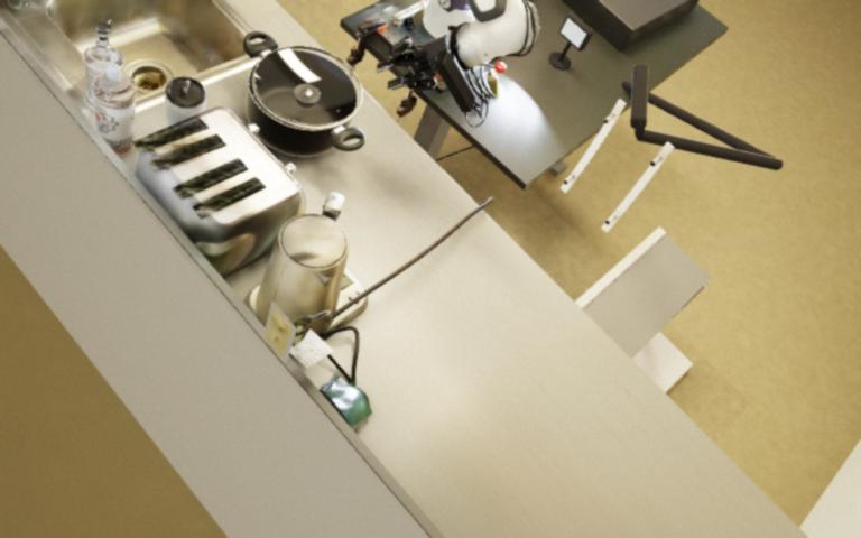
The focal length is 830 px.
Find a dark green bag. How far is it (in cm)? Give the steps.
Pixel: (339, 398)
Opposite edges: (328, 381), (366, 419)
Size in the image = √((366 - 328)² + (419 - 381)²) = 54 px
Physical size ≈ 10.2 cm
Distance from the camera = focal length × physical size / size in the image = 830 × 10.2 / 54 = 156.8 cm
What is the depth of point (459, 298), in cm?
179.6
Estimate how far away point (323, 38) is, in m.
3.515
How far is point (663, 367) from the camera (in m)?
3.019
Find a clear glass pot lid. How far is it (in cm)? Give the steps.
Pixel: (286, 95)
Opposite edges: (252, 74), (361, 101)
Size in the image = √((361 - 252)² + (101 - 74)²) = 112 px
Physical size ≈ 24.9 cm
Distance from the camera = focal length × physical size / size in the image = 830 × 24.9 / 112 = 184.5 cm
